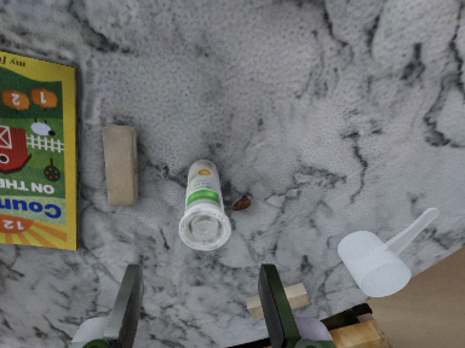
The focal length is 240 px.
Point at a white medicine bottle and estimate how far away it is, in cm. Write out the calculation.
Pixel: (204, 173)
Opposite edges: (186, 187), (220, 185)
Apparent span = √((220 - 186)² + (187 - 185)²) = 34 px
True span ≈ 2.7 cm
Depth = focal length × true span / apparent span = 240 × 2.7 / 34 = 19.1 cm
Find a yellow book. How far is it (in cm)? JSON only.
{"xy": [6, 173], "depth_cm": 22.4}
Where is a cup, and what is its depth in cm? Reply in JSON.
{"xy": [362, 257], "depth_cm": 24.1}
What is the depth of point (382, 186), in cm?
24.3
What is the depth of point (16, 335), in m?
0.356
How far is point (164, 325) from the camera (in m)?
0.346
